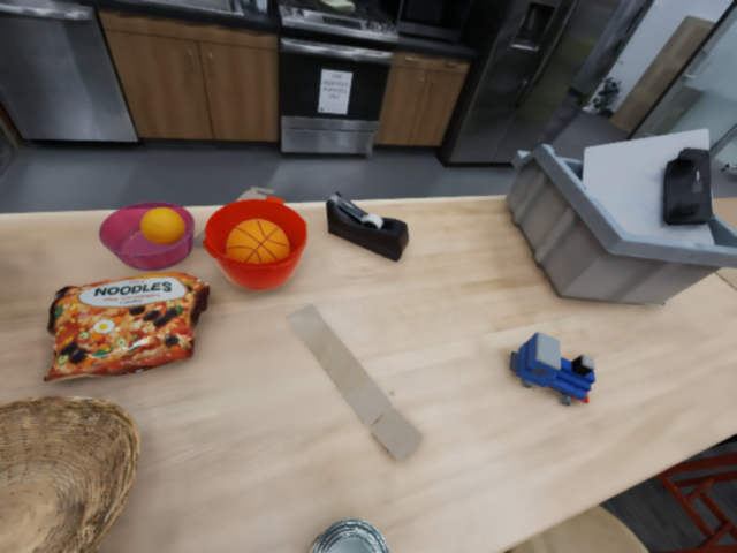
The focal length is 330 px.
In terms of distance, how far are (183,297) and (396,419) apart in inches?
12.22

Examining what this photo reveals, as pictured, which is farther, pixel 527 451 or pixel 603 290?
pixel 603 290

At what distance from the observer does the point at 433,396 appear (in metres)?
0.434

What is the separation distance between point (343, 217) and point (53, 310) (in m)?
0.396

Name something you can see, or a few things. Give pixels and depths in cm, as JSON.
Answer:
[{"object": "blue toy brick train", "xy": [546, 363], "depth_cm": 42.8}, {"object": "grey plastic bin", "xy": [537, 197], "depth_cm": 67.4}, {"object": "flat strip", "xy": [365, 401], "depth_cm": 41.0}, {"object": "black tape dispenser", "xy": [392, 242], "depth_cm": 56.1}, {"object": "red bowl", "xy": [253, 277], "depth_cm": 44.2}, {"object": "brown basket", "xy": [16, 536], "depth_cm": 27.8}]

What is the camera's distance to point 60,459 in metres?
0.313

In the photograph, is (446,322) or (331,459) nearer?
(331,459)

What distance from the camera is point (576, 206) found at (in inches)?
21.63

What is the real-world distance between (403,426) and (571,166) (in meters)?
0.699

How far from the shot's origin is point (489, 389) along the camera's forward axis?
0.456m

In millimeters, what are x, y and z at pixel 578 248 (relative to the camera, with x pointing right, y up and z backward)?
(362, 49, -560)

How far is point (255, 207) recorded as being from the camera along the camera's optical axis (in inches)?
20.13

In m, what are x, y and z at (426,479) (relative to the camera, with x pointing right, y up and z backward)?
(0.066, -0.230, -0.367)

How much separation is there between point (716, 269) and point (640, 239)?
220mm

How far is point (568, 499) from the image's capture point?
38.2cm

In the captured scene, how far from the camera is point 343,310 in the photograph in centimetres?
49.8

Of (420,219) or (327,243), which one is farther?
(420,219)

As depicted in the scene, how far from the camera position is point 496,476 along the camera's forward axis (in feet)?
1.259
